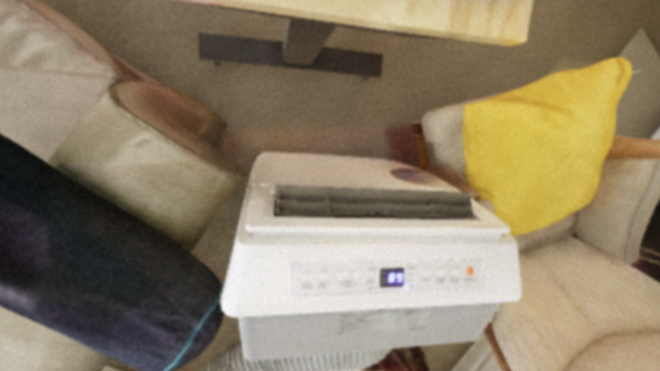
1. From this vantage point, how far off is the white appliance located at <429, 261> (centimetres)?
47.5
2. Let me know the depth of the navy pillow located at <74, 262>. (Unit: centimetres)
38.6
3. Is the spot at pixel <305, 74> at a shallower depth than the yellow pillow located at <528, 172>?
No.
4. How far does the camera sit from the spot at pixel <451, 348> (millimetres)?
1534
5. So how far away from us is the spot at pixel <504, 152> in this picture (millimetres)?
739
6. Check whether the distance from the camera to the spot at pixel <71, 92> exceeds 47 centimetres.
Yes.
